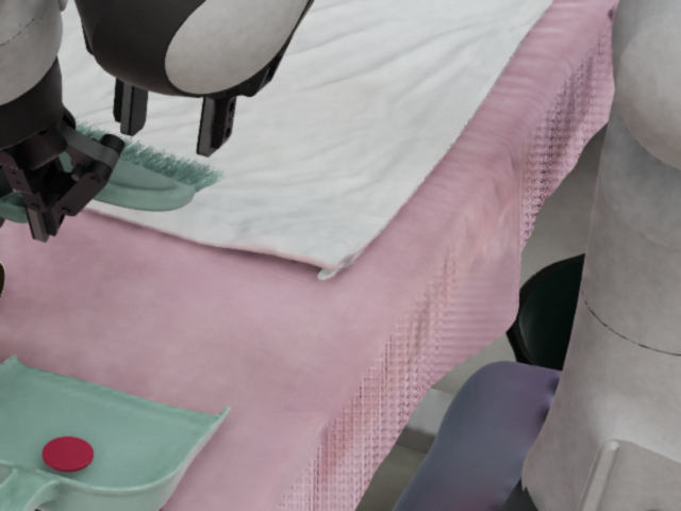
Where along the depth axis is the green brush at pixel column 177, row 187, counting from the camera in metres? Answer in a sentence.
The depth of the green brush at pixel column 177, row 187 is 1.48 m.
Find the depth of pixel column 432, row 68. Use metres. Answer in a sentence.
The distance from the camera to pixel column 432, row 68 is 1.88 m.
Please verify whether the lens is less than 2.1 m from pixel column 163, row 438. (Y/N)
Y
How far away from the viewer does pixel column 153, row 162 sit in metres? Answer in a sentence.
Pixel column 153, row 162 sits 1.54 m from the camera.
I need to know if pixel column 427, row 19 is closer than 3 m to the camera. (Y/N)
Y
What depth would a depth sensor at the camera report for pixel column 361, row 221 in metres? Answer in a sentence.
Seen from the camera, pixel column 361, row 221 lies at a depth of 1.71 m.
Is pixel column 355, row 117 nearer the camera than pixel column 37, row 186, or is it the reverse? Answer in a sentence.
Of pixel column 355, row 117 and pixel column 37, row 186, the shallower in depth is pixel column 37, row 186.
